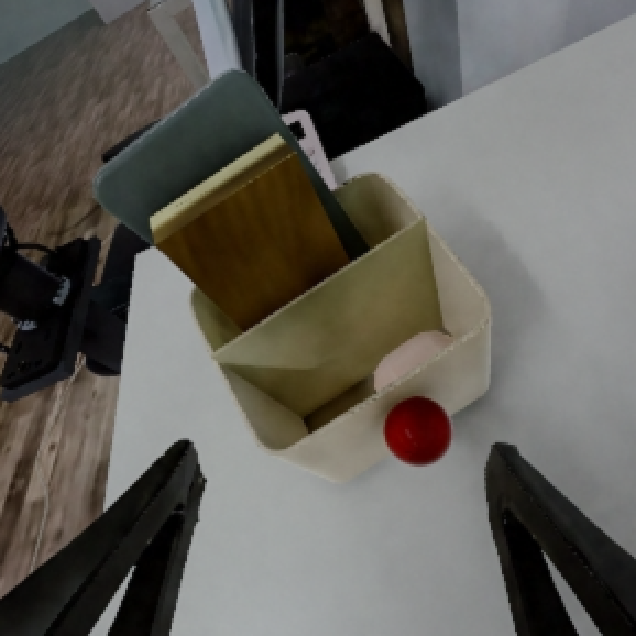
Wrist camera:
the brown rectangular block @ (278, 256) lateral displacement from the jaws (centimetres) ... left 2.7
approach-axis distance from the fingertips to the brown rectangular block @ (278, 256) (centimetres) ... 9.3
estimated depth of the beige pen holder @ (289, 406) (centimetres) ... 23.9
lateral gap from the gripper to the surface at (243, 346) (centimetres) ... left 4.6
fingertips → the surface at (185, 172) (centimetres) ... 13.2
left or right from the fingertips to the beige pen holder ... left
